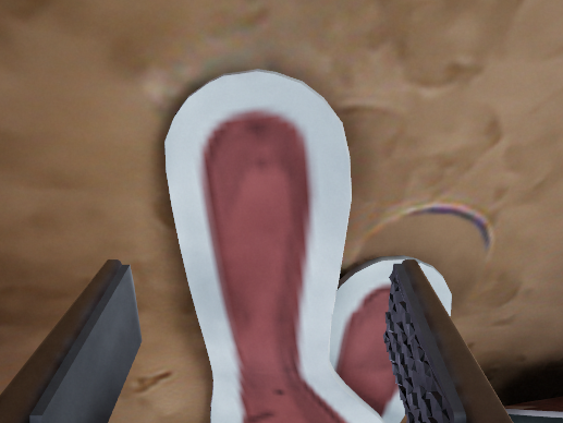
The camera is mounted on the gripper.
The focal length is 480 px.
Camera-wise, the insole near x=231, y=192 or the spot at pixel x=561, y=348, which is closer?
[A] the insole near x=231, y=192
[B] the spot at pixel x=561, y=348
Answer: [A]
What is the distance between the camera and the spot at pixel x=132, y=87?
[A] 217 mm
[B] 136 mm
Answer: [B]
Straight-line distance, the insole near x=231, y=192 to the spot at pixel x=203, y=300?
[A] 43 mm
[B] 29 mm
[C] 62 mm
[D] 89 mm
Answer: [A]
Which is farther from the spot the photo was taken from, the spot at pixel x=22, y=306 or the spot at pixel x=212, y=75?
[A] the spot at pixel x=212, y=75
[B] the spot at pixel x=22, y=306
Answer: [B]
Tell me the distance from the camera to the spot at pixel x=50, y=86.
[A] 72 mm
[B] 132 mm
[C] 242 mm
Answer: [B]
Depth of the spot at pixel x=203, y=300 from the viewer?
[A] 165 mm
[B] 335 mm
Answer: [A]
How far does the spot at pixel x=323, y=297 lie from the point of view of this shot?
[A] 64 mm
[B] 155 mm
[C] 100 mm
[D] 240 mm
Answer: [B]
